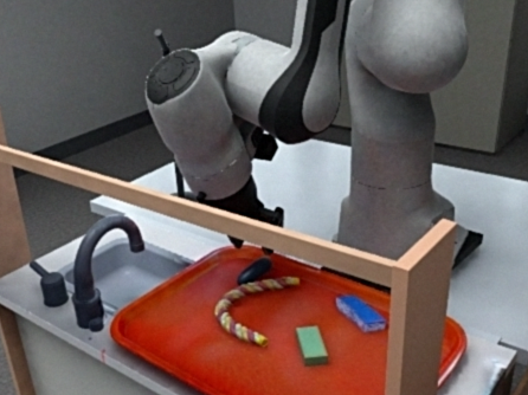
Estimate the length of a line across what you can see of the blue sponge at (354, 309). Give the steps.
Real size ≈ 7.4 cm
Edge pixels: (338, 296), (380, 329)
Size in the image = √((380 - 338)² + (329 - 296)²) = 53 px
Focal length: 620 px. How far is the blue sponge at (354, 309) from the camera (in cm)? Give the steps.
Depth = focal length · real size / size in the image = 620 · 7.4 / 53 = 86.6 cm
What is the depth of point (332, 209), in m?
1.159
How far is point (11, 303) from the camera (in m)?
0.958
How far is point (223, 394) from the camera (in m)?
0.709
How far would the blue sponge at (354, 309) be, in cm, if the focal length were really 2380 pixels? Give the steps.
Depth = focal length · real size / size in the image = 2380 · 7.4 / 53 = 332.3 cm
